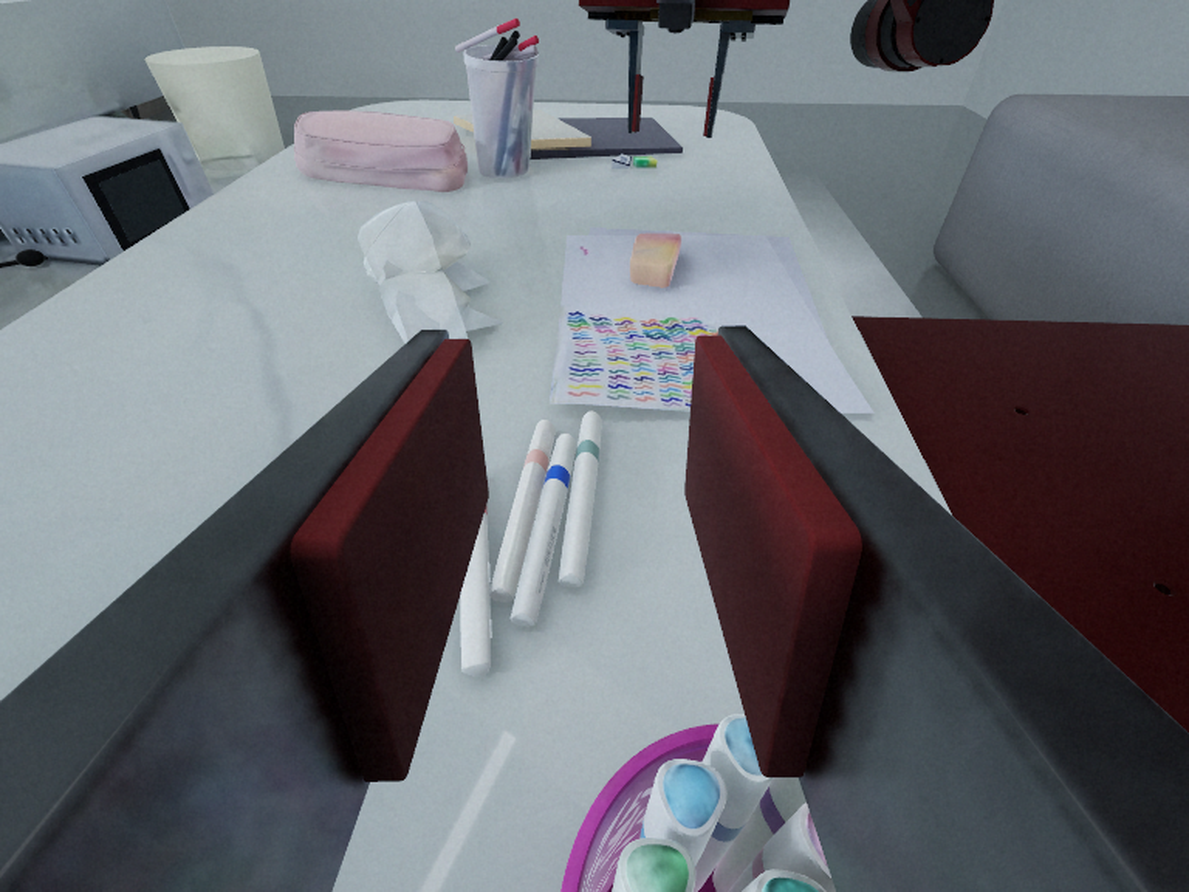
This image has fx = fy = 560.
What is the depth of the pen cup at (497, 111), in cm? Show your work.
Actual size ~ 7.2 cm
Edges: (472, 111), (532, 111)
Size in pixels = 532 - 472 = 60 px
Distance = focal length * actual size / size in pixels = 560 * 7.2 / 60 = 67.2 cm
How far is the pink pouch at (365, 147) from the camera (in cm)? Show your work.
Actual size ~ 21.4 cm
Edges: (294, 140), (467, 158)
Size in pixels = sqrt((467 - 294)**2 + (158 - 140)**2) = 174 px
Distance = focal length * actual size / size in pixels = 560 * 21.4 / 174 = 68.9 cm
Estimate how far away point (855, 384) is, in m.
0.402
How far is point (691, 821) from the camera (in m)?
0.099
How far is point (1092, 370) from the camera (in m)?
0.585
